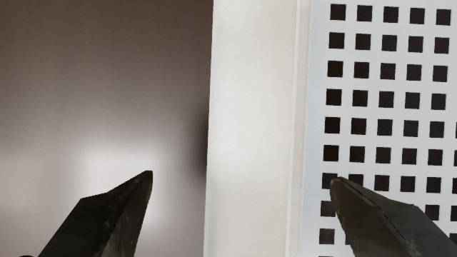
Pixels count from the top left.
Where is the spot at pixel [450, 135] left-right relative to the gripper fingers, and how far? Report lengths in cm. right by 8.1
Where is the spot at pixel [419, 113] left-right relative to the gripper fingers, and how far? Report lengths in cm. right by 6.8
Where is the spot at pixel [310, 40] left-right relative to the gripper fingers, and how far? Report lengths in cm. right by 2.6
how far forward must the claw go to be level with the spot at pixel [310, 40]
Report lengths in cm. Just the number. 2.2
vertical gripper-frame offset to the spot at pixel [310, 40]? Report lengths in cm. up by 4.7
